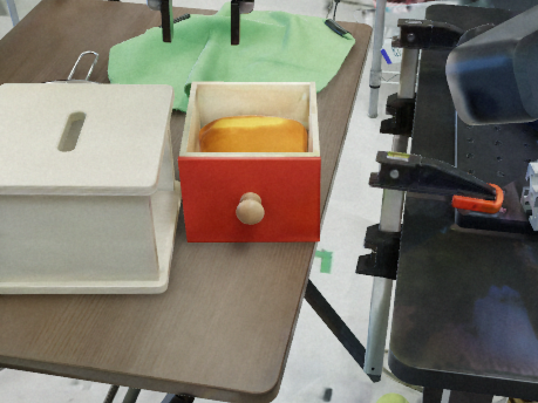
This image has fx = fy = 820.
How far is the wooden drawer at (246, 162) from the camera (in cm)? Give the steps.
True size ~ 11.5 cm
Edge pixels: (178, 162), (320, 162)
Size in pixels = 320 - 178 = 142 px
Depth = focal length * true size / size in pixels = 820 * 11.5 / 142 = 66.4 cm
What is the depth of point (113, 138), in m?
0.65
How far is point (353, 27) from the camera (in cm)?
105.9
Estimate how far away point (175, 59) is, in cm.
97.1
